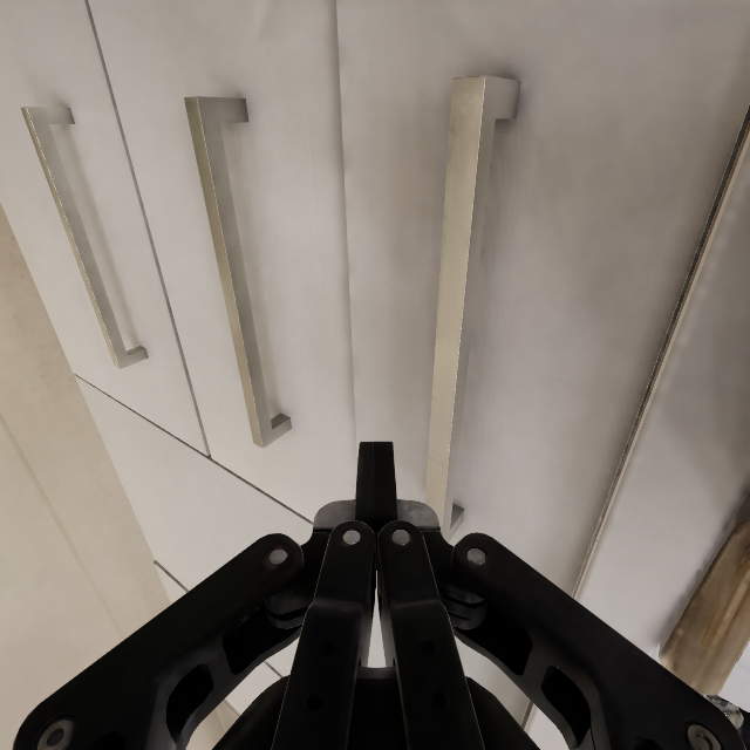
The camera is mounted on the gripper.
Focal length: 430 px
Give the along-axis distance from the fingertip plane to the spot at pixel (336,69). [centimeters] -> 12.8 cm
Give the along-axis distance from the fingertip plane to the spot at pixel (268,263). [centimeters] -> 17.1 cm
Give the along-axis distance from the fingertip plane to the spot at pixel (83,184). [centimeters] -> 31.1 cm
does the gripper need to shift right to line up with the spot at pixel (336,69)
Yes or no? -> No
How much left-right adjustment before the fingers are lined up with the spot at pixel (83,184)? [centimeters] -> 26.9 cm to the left
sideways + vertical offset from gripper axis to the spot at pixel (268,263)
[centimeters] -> 7.2 cm to the left, 2.8 cm up
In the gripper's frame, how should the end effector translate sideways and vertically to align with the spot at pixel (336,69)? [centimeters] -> 1.9 cm to the left, 13.1 cm up
